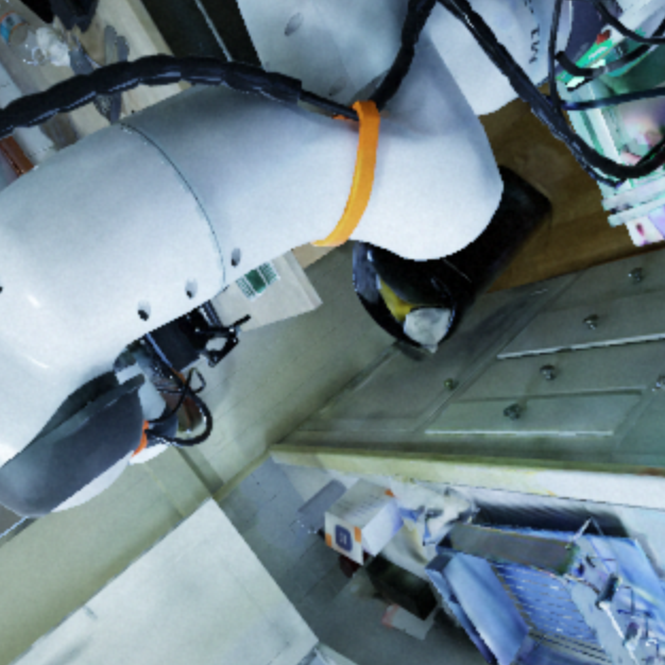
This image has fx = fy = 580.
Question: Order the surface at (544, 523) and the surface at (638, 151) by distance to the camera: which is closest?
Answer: The surface at (638, 151), it seems.

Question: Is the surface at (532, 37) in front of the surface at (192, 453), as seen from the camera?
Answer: yes

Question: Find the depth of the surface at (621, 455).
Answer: The surface at (621, 455) sits about 823 millimetres away.

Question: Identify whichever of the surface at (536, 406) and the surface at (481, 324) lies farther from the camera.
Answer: It would be the surface at (481, 324).

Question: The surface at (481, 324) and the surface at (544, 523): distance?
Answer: Looks like 857 millimetres.

